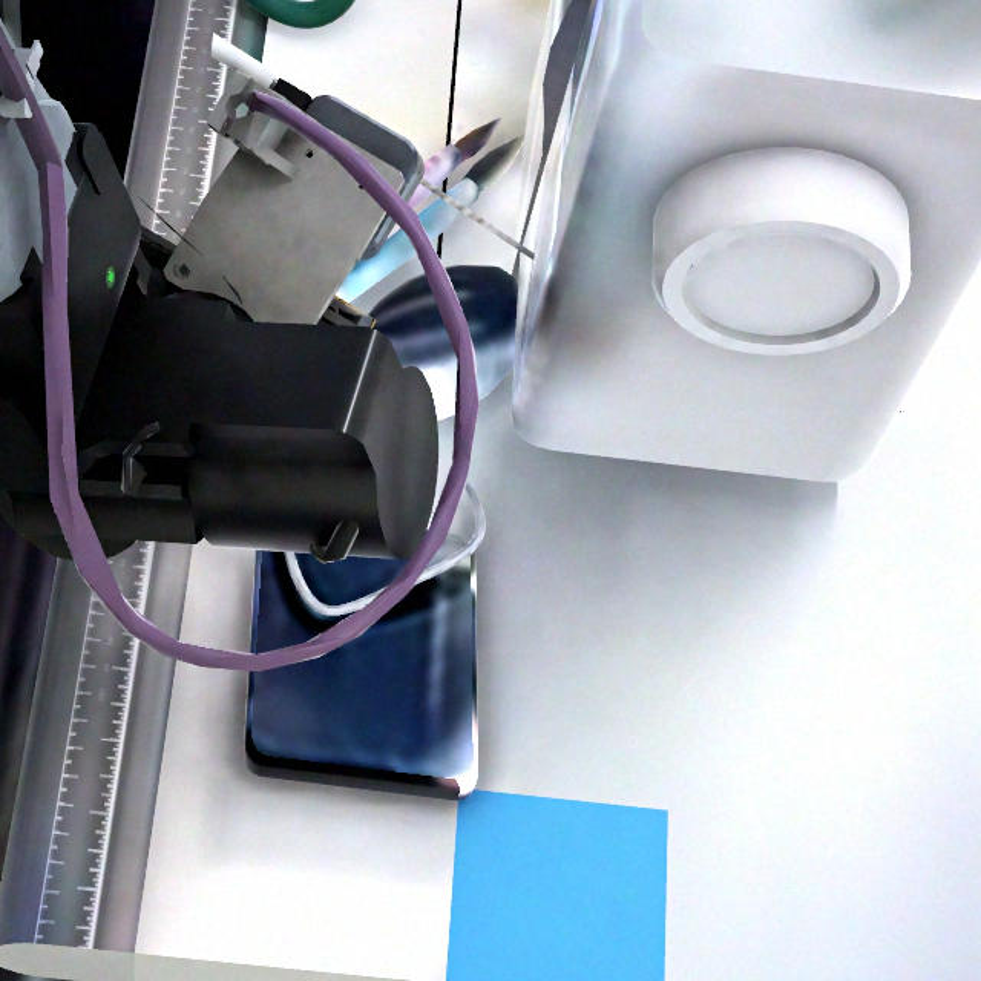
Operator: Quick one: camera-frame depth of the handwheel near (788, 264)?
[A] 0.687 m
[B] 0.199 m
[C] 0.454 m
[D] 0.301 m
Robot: [A]
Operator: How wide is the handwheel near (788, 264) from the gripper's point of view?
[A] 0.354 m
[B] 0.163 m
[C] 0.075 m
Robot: [C]
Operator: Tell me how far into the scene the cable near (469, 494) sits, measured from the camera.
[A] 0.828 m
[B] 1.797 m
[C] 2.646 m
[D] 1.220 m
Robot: [A]
